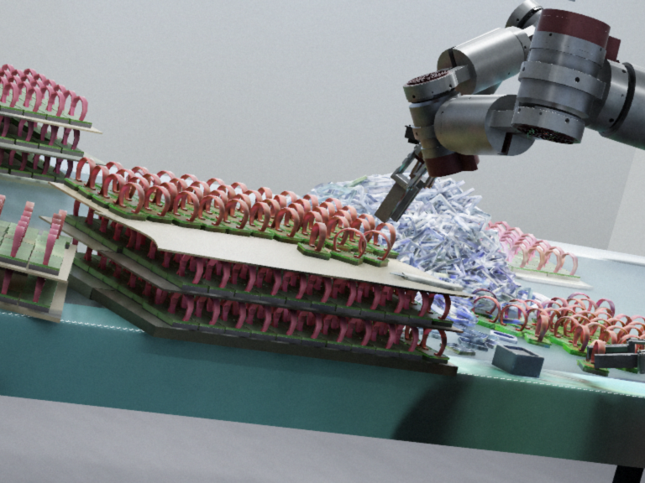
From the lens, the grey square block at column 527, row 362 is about 4.4 metres away.
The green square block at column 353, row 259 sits 4.2 metres from the camera.
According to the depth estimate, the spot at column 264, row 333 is 4.1 metres from the camera.
